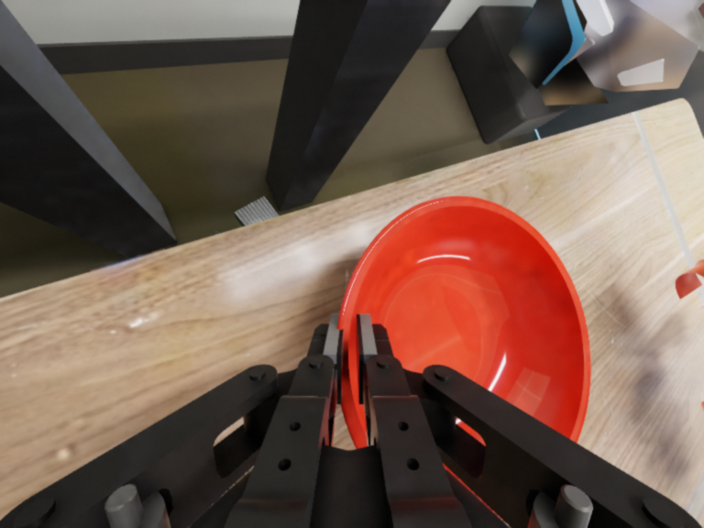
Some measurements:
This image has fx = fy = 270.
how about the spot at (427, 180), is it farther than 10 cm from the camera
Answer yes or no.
Yes

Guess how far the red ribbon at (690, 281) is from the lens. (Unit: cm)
28.0 cm

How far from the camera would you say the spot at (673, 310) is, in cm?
36.7 cm

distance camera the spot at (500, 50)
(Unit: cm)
132.3 cm

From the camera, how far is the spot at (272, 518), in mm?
43 mm

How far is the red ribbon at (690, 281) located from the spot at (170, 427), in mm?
445 mm

